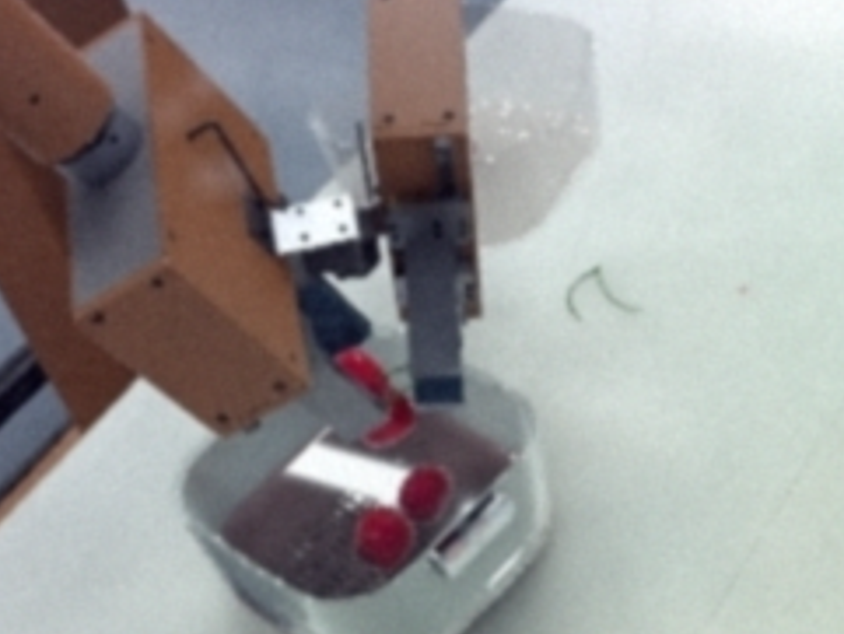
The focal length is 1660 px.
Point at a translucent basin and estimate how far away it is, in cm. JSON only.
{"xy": [306, 555], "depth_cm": 82.3}
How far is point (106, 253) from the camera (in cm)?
60.4
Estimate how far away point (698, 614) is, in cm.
79.1
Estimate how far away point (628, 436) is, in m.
0.878
